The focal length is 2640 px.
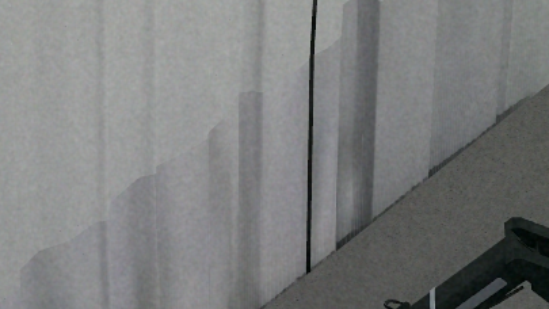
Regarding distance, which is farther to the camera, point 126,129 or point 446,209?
point 446,209

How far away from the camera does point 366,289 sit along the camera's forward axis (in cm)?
413.5

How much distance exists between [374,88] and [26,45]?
91.8cm

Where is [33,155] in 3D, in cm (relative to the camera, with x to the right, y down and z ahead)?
(-32.0, 0.1, 350.6)

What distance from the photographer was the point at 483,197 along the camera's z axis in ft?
14.169

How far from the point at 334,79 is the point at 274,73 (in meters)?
0.168

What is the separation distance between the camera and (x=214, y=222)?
3942 mm

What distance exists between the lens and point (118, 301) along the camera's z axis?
3830 millimetres

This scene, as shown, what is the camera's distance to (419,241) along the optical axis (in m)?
4.227

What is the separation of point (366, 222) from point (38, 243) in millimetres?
892

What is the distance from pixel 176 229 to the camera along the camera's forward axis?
12.669ft

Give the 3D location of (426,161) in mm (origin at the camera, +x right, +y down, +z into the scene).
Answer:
(253, 12, 4400)

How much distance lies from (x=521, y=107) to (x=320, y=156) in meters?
0.546

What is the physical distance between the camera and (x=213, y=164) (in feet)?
12.685

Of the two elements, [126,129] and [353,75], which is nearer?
[126,129]

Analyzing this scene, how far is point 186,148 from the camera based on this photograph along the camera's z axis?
3.779 metres

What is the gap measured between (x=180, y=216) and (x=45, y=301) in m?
0.273

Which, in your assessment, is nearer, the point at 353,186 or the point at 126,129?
the point at 126,129

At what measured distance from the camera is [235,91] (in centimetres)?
386.3

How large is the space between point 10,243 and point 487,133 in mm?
1195

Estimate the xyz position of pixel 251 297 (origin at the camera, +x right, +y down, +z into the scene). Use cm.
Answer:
(-3.6, 22.5, 415.5)
